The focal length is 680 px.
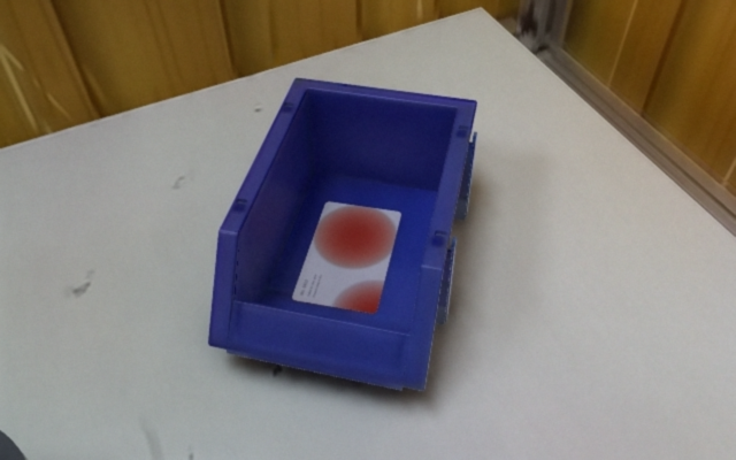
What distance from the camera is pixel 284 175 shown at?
0.429 meters

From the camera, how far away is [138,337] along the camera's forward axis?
0.416m

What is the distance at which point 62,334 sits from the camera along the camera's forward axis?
41.9cm

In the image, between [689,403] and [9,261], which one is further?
[9,261]

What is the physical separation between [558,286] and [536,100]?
187 mm

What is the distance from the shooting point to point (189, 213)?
0.482m

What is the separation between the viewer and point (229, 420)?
0.379 m

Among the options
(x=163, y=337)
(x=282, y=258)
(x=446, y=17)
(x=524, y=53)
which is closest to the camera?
(x=163, y=337)

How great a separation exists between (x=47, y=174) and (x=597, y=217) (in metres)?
0.402

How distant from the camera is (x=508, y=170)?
0.502 meters

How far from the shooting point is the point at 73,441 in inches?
14.69

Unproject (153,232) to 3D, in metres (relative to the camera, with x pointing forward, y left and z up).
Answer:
(0.471, 0.148, -0.002)

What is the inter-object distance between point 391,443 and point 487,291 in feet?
0.384

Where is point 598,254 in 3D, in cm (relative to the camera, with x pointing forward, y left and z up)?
(44.8, -15.1, -1.6)

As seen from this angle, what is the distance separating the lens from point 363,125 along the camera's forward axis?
45.8 cm

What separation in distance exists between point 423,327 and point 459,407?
60 millimetres

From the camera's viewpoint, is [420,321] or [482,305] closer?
[420,321]
